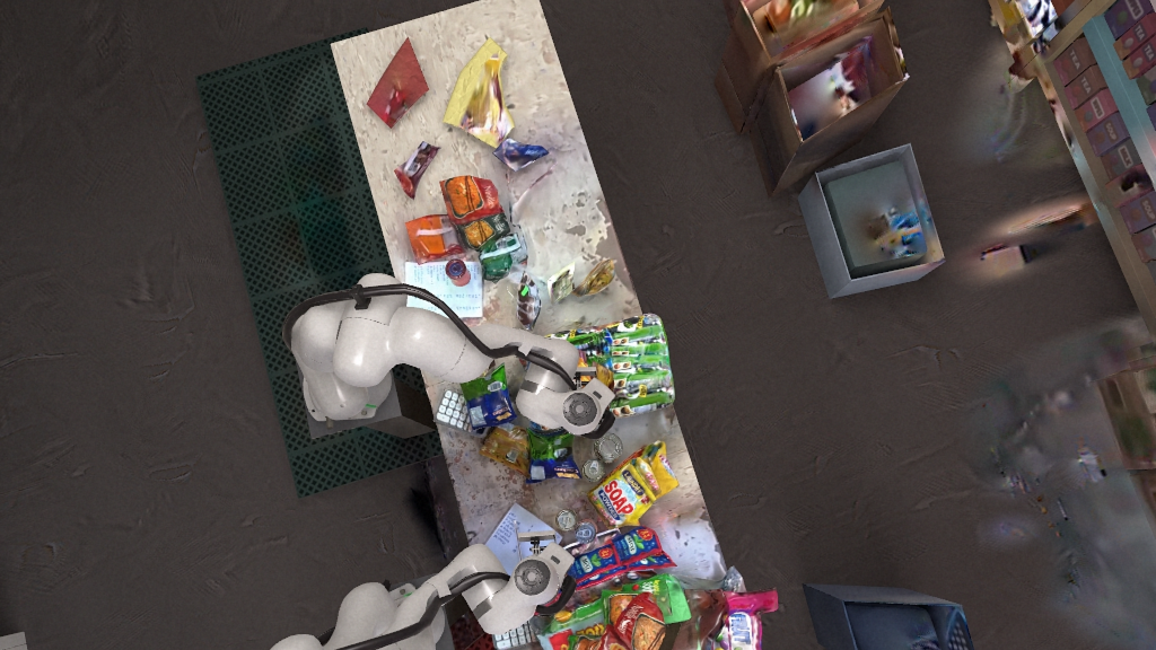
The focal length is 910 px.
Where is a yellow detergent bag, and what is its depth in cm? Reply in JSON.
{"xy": [612, 503], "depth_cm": 220.3}
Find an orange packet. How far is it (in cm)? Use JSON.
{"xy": [431, 238], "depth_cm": 239.5}
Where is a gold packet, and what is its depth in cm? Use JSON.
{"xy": [508, 437], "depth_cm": 227.1}
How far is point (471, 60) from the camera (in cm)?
247.0
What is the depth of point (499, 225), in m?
2.371
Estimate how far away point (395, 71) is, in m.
2.485
